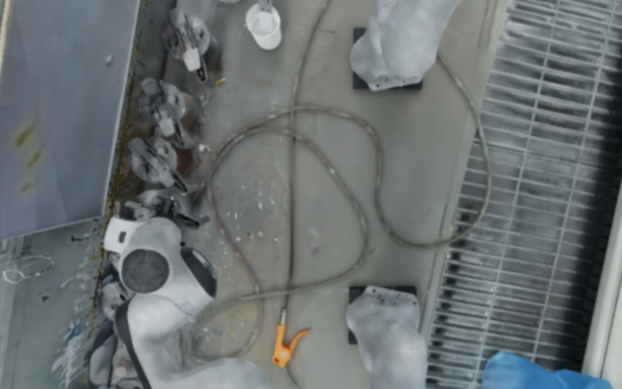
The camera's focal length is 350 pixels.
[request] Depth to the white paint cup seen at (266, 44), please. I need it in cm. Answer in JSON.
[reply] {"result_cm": 94.4}
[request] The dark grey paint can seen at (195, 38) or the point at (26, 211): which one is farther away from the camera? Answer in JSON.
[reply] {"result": "dark grey paint can seen at (195, 38)"}
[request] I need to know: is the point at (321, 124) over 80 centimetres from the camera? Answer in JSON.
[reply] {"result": true}
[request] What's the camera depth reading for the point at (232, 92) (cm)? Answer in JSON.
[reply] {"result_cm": 101.5}
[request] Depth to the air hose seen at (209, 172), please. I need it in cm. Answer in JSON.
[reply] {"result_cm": 101.8}
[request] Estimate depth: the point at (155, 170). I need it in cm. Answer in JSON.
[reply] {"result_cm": 89.8}
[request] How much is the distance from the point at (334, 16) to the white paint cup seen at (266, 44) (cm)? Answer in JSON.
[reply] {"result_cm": 22.6}
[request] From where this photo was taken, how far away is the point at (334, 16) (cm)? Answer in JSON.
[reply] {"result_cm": 99.1}
